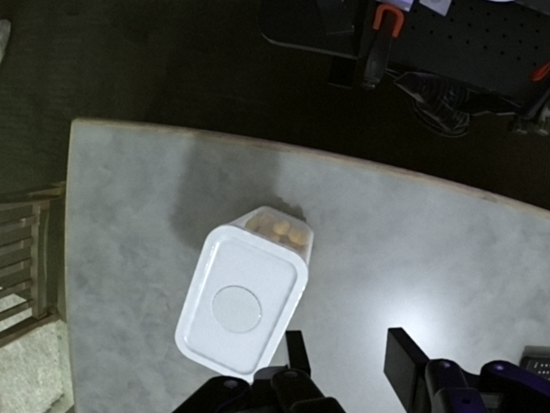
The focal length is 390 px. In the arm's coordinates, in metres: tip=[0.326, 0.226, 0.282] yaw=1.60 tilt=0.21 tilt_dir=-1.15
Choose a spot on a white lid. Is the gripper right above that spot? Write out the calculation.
White lid: pixel (274, 276)
Where the gripper would land: (347, 212)
Error right in the picture ≈ -0.067 m
Error up in the picture ≈ -0.038 m
Picture right, in the arm's axes = (cos(yaw), sin(yaw)) = (cos(1.60), sin(1.60)) = (-0.029, 1.000)
Picture up, in the arm's axes = (-sin(yaw), cos(yaw)) = (-1.000, -0.029)
Move = error right * picture right + error up * picture up = -0.067 * (-0.029, 1.000) + (-0.038) * (-1.000, -0.029) = (0.040, -0.066) m
Goal = tip + move = (0.326, 0.226) + (0.040, -0.066) = (0.366, 0.160) m
Length of the move = sqrt(0.040^2 + (-0.066)^2) = 0.077 m
Lined up (within 0.02 m)? 0.077 >= 0.02, so no
